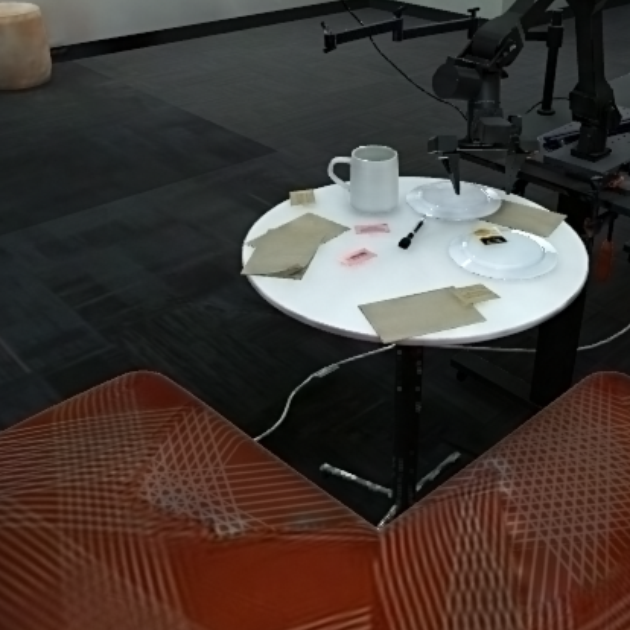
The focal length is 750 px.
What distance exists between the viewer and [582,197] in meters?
1.470

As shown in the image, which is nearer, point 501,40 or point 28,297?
point 501,40

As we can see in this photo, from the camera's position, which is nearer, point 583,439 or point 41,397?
point 583,439

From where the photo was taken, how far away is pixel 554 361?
1805mm

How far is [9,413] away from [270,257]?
1149mm

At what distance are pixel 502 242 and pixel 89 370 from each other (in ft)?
4.567

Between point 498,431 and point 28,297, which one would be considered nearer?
point 498,431

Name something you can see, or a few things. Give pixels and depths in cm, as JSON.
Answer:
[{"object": "brown paper", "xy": [545, 224], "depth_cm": 136.8}, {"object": "large white plate", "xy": [463, 204], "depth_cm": 142.3}]

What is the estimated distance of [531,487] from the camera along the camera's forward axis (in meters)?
1.188

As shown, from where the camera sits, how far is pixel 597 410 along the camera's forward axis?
4.422ft

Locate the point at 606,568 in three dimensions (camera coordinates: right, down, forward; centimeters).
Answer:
(41.1, 35.7, 105.2)

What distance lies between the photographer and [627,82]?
2071mm

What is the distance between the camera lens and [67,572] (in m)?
1.093

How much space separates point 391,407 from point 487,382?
267 mm

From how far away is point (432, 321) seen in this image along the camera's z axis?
1.108 metres

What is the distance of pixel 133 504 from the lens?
3.925 ft

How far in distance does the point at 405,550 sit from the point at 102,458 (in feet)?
1.721

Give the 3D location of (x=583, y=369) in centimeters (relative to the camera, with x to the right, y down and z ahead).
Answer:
(78.1, 15.7, 215.1)
